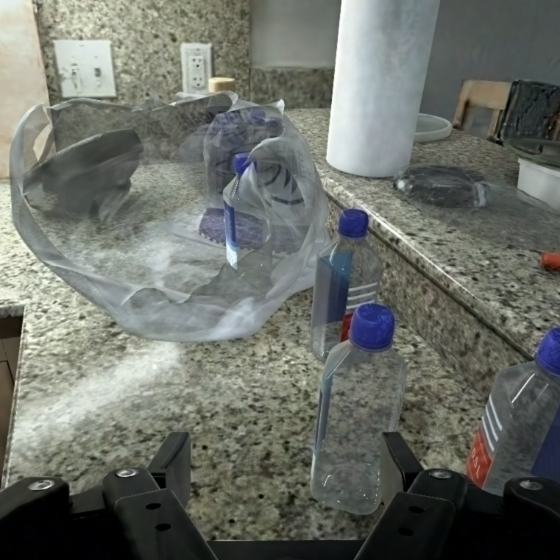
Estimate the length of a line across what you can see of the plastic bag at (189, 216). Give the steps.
True size ≈ 33.5 cm
Opposite edges: (16, 230), (327, 205)
Size in the image = √((327 - 16)² + (230 - 205)²) = 312 px
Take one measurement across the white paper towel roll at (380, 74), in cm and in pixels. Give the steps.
True size ≈ 14.4 cm
Opposite edges: (334, 70), (425, 79)
Size in the image = √((425 - 334)² + (79 - 70)²) = 91 px
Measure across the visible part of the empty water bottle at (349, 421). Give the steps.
True size ≈ 5.9 cm
Opposite edges: (317, 416), (396, 430)
Size in the image = √((396 - 317)² + (430 - 416)²) = 80 px
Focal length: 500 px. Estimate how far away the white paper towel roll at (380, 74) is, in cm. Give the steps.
Depth = focal length × true size / size in the image = 500 × 14.4 / 91 = 79.1 cm
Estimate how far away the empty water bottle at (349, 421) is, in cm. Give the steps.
Depth = focal length × true size / size in the image = 500 × 5.9 / 80 = 36.9 cm
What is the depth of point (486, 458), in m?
0.378
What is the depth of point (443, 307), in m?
0.588
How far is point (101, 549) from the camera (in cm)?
11.4
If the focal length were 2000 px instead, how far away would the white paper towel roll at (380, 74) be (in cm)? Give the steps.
Depth = focal length × true size / size in the image = 2000 × 14.4 / 91 = 316.5 cm
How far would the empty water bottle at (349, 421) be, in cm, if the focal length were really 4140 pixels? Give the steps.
Depth = focal length × true size / size in the image = 4140 × 5.9 / 80 = 305.3 cm
